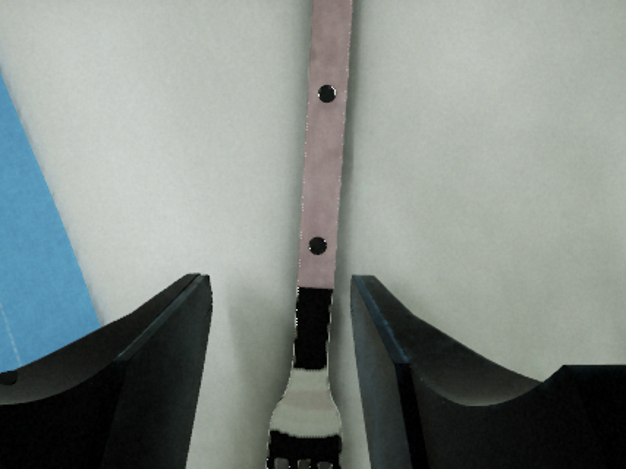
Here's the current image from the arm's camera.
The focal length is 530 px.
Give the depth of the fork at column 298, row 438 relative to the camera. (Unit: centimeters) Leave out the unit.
17.0

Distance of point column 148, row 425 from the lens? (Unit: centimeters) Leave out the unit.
9.6

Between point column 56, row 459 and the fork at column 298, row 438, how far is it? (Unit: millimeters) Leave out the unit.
114

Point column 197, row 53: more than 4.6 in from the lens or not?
Yes

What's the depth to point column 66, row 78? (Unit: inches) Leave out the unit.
6.7

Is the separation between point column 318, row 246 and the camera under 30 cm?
Yes

